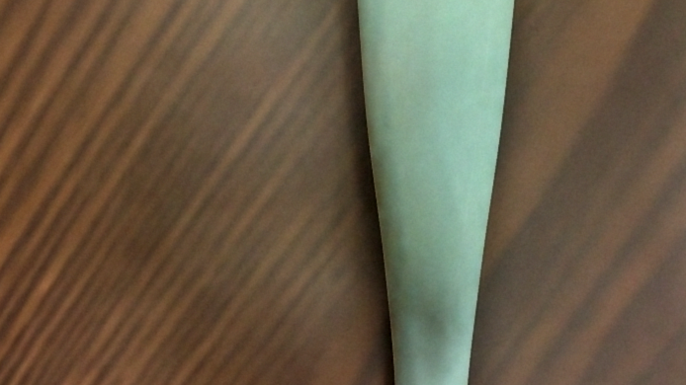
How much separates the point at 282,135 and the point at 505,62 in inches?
1.46

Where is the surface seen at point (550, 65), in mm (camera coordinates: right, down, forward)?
(32, -20, 112)

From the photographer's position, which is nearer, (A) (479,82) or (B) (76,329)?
(A) (479,82)

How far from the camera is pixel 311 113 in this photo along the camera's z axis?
0.117 m

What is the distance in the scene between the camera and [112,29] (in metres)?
0.115

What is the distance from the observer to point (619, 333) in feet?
0.412

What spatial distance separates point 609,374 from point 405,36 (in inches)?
2.79

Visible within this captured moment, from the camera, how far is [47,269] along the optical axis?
129mm

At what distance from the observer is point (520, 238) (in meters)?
0.121

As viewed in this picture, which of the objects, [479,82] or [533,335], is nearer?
[479,82]

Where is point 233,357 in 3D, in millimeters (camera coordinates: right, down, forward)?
(-20, 30, 132)

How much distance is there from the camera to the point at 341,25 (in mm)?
112

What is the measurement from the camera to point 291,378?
133 mm

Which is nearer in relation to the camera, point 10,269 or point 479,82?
point 479,82

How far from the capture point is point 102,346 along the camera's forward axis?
133mm

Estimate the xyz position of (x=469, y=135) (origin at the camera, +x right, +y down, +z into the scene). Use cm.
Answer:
(1.8, -0.8, 10.7)

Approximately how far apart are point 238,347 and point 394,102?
55 mm

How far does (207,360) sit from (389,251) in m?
0.042

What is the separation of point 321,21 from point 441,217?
0.035 metres

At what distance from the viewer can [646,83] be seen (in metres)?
0.112

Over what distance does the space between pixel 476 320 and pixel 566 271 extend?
1.7cm
